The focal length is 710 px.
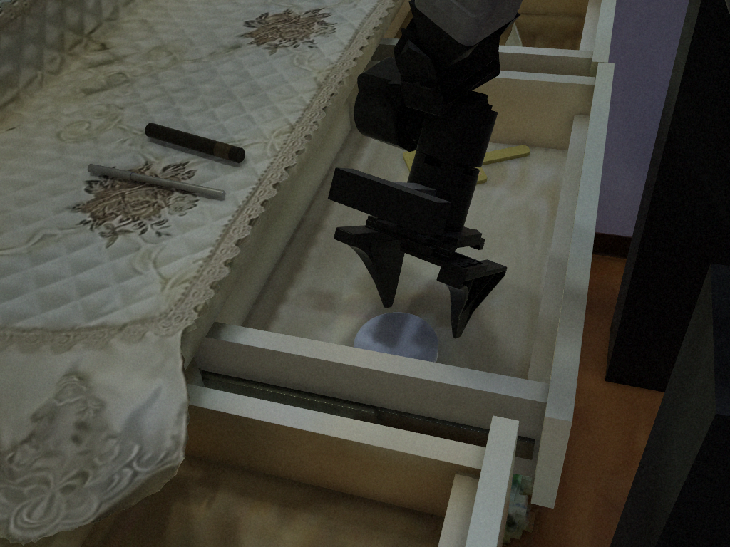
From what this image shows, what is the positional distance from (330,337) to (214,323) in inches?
5.44

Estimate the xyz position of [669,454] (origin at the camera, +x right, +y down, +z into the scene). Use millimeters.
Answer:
(249, 148, 582)

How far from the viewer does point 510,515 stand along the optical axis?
115.4 centimetres

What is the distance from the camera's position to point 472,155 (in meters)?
0.574

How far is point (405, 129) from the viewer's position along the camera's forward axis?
0.611 meters

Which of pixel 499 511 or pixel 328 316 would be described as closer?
pixel 499 511

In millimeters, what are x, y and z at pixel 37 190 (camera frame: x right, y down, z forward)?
(-310, -79, 672)

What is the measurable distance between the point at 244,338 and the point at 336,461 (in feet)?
0.415

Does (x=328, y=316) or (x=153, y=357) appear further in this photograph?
(x=328, y=316)

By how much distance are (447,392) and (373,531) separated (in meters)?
0.120

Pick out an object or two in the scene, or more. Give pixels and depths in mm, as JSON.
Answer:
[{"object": "slim silver pen", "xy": [141, 177], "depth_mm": 661}, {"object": "black pen", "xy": [199, 144], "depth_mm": 683}]

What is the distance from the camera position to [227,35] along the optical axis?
876mm

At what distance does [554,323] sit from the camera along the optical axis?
0.619 meters

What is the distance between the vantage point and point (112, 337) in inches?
20.83

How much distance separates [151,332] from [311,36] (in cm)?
47.2

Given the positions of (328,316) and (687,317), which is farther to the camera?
(687,317)

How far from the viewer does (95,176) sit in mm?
681

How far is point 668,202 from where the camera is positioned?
1.059 metres
